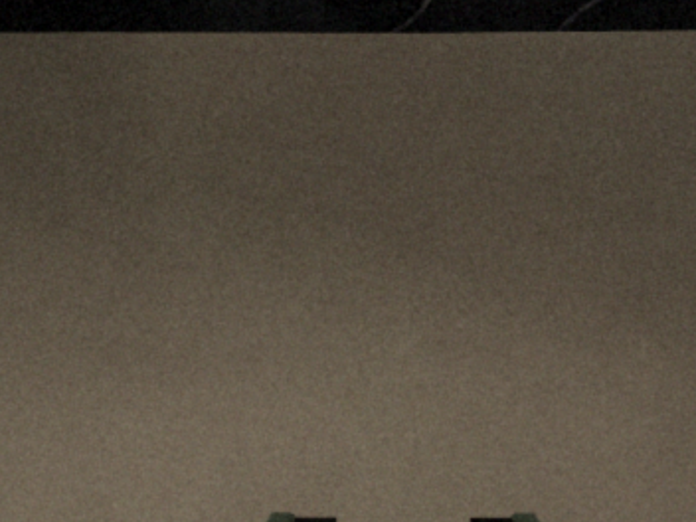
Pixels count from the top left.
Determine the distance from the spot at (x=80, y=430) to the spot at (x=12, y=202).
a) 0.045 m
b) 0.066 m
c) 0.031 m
b) 0.066 m
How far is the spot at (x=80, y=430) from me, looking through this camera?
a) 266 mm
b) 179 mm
a) 266 mm
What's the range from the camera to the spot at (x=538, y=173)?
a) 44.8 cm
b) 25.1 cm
b) 25.1 cm
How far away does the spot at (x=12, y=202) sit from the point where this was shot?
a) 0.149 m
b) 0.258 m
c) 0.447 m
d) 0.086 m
b) 0.258 m
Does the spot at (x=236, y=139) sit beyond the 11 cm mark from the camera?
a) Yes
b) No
a) Yes
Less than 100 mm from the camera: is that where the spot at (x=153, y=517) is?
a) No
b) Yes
a) No
